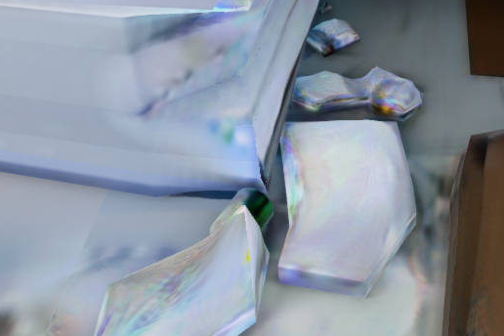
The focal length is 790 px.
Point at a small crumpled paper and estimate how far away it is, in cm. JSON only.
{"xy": [330, 33], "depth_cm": 93.4}
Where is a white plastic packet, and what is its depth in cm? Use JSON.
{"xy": [206, 278], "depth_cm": 61.0}
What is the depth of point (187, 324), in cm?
59.4
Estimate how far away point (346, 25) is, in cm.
94.5
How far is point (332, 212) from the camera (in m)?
0.673
